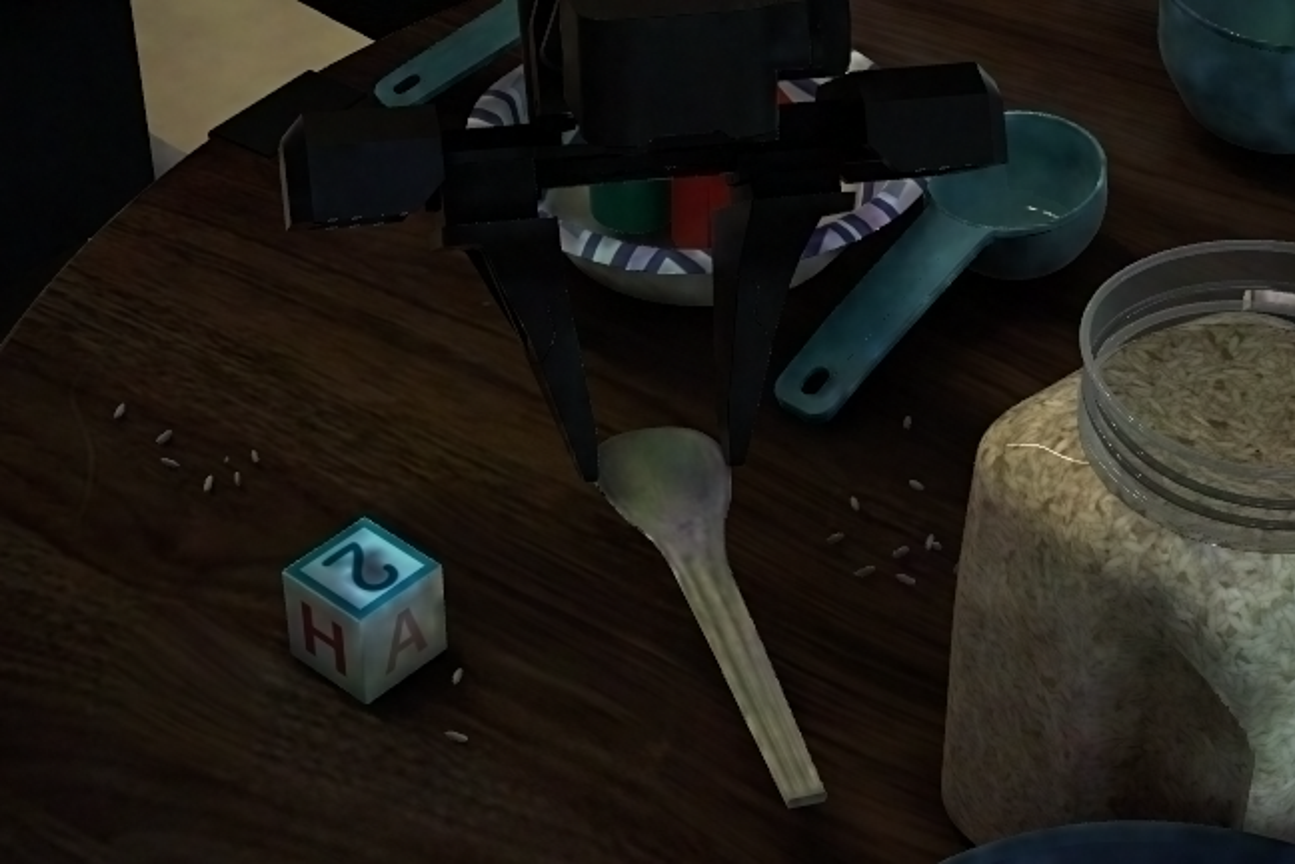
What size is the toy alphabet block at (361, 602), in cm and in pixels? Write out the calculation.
Actual size: about 4.1 cm
Endpoints: (321, 544), (411, 673)
Size in pixels = sqrt((411 - 321)^2 + (673 - 544)^2) = 157 px
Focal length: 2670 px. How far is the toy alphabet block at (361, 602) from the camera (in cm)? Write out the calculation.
Distance from the camera = focal length * actual size / size in pixels = 2670 * 4.1 / 157 = 69.7 cm
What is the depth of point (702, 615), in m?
0.67
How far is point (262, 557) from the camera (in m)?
0.74
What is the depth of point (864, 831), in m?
0.67
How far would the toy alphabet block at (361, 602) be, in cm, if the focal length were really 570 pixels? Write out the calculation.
Distance from the camera = focal length * actual size / size in pixels = 570 * 4.1 / 157 = 14.9 cm
